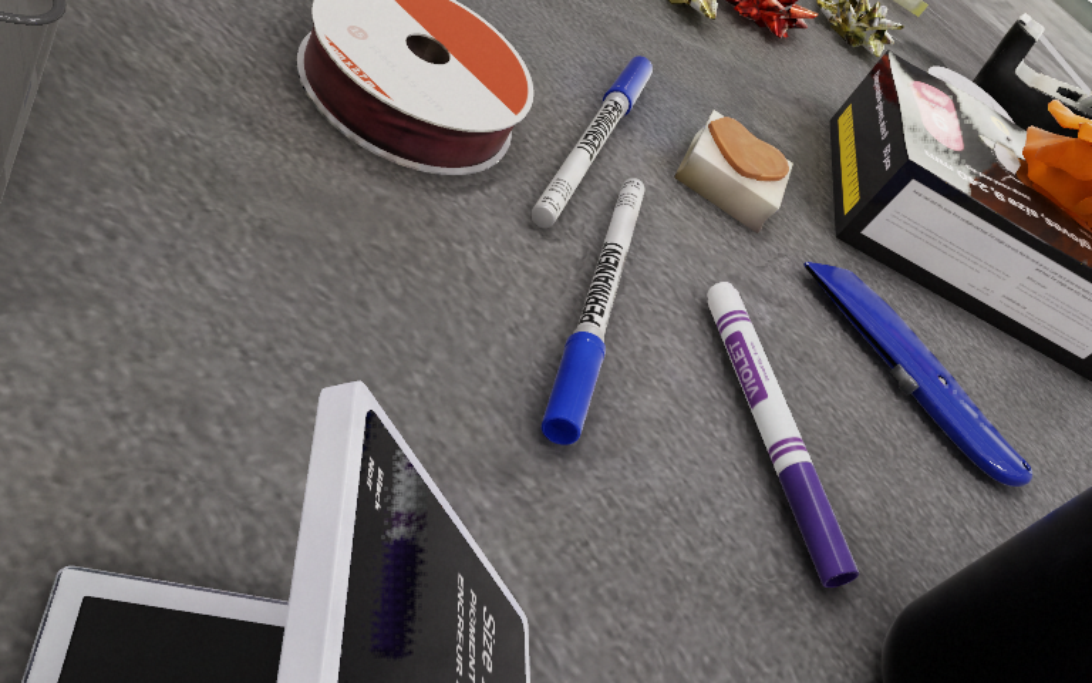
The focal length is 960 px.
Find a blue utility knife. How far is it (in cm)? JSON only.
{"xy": [984, 441], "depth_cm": 43.7}
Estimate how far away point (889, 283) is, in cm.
51.9
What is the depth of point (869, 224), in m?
0.51
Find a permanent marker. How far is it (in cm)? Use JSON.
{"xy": [558, 198], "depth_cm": 40.4}
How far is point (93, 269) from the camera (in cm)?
29.2
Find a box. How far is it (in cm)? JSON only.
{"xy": [899, 189], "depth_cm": 49.3}
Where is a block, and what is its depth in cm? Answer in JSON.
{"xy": [708, 171], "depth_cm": 47.2}
